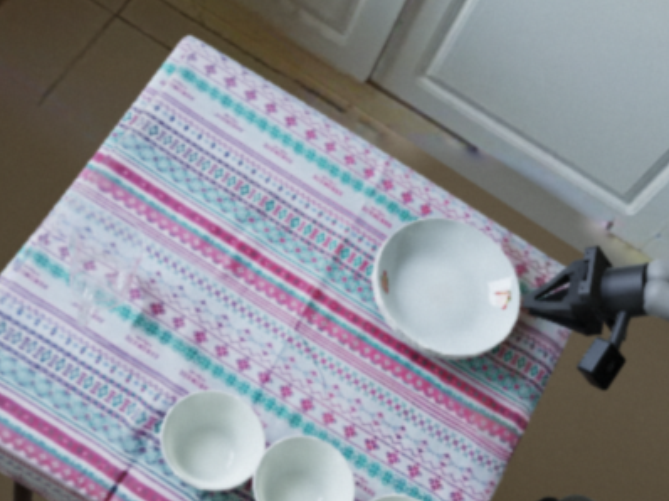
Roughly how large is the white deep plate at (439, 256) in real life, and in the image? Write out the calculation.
Actual size ≈ 17.9 cm
Edges: (393, 232), (502, 341)
Size in the image = sqrt((502 - 393)^2 + (341 - 232)^2) = 154 px
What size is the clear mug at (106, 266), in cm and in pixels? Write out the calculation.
Actual size ≈ 11.1 cm
Edges: (104, 208), (109, 309)
Size in the image = sqrt((109 - 104)^2 + (309 - 208)^2) = 101 px
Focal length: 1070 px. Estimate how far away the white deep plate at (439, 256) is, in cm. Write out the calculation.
Distance = focal length * actual size / size in the image = 1070 * 17.9 / 154 = 124.4 cm
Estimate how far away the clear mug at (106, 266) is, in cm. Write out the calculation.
Distance = focal length * actual size / size in the image = 1070 * 11.1 / 101 = 117.6 cm
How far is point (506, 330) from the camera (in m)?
1.241
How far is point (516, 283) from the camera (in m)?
1.265
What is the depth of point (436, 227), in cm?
127.4
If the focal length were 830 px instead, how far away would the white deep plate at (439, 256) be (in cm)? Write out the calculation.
Distance = focal length * actual size / size in the image = 830 * 17.9 / 154 = 96.5 cm
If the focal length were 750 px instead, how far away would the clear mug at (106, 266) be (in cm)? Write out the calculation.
Distance = focal length * actual size / size in the image = 750 * 11.1 / 101 = 82.4 cm
